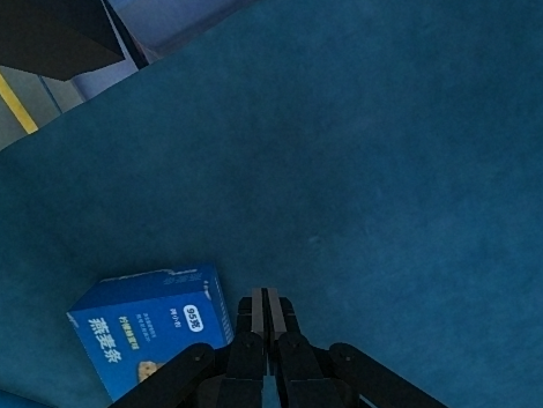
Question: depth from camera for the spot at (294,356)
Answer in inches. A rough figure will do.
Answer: It's about 3 inches away.

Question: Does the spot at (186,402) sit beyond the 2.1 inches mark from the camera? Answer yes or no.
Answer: yes

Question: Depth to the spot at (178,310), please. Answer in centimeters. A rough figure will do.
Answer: Estimated at 16 centimeters.

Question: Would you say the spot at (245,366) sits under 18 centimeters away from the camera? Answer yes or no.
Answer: yes

